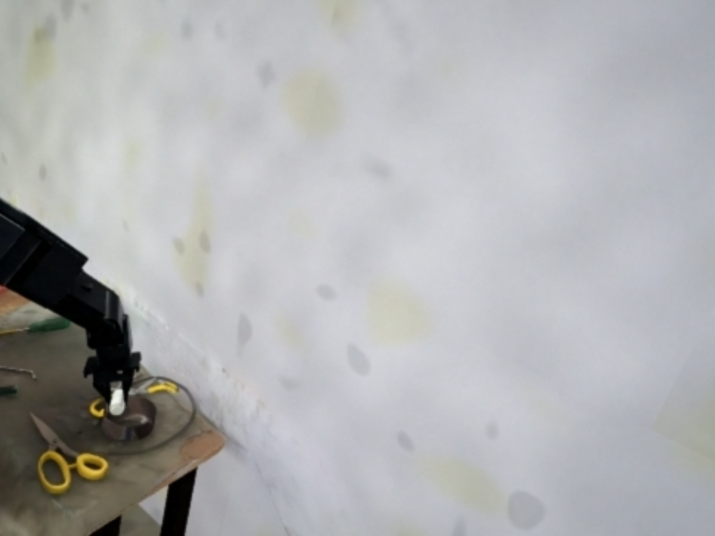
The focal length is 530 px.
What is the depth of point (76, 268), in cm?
87.1
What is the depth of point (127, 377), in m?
1.06
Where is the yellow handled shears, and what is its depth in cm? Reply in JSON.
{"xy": [50, 452], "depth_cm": 101.2}
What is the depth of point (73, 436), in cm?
108.2
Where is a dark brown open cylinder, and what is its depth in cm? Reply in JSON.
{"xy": [133, 411], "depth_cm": 118.7}
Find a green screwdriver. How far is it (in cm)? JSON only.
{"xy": [50, 327], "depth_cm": 140.2}
